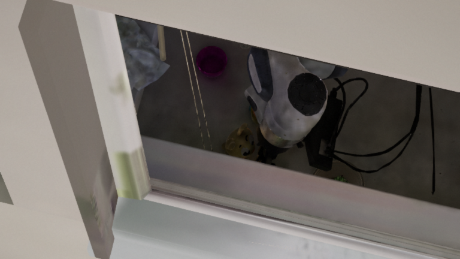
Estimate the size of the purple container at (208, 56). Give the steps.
Actual size ≈ 6.2 cm
Edge pixels: (211, 46), (211, 77)
Size in the image = 77 − 46 = 31 px
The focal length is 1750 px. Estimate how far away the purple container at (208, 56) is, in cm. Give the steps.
Distance = focal length × actual size / size in the image = 1750 × 6.2 / 31 = 350.0 cm
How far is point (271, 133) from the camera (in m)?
3.056
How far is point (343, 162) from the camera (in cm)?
310.2
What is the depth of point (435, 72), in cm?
201.2
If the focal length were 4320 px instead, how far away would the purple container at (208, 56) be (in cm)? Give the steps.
Distance = focal length × actual size / size in the image = 4320 × 6.2 / 31 = 864.0 cm
